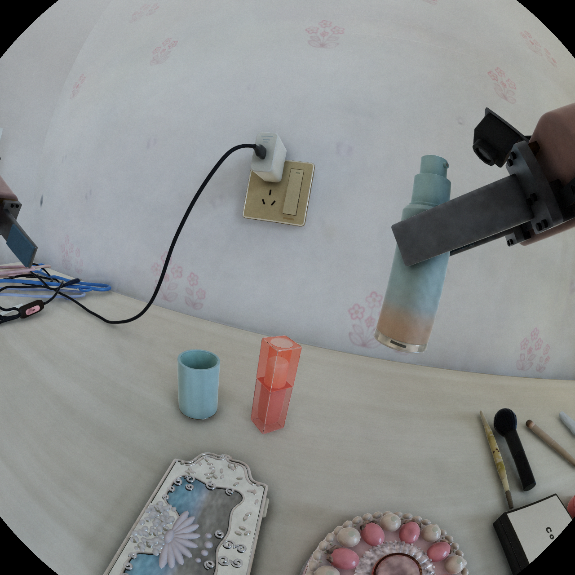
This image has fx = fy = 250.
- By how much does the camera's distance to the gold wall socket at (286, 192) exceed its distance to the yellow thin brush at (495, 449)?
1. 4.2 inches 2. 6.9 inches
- 2
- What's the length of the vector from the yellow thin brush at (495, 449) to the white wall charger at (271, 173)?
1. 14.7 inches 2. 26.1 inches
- 1
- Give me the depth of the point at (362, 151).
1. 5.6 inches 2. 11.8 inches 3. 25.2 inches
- 2
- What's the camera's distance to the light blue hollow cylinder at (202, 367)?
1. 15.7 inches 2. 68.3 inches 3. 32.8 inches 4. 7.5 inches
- 4
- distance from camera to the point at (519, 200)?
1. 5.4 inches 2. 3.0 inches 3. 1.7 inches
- 2
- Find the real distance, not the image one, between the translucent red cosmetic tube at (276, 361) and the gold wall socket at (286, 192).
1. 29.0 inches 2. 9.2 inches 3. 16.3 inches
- 2
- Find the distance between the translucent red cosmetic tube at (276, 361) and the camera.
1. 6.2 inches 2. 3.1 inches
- 1
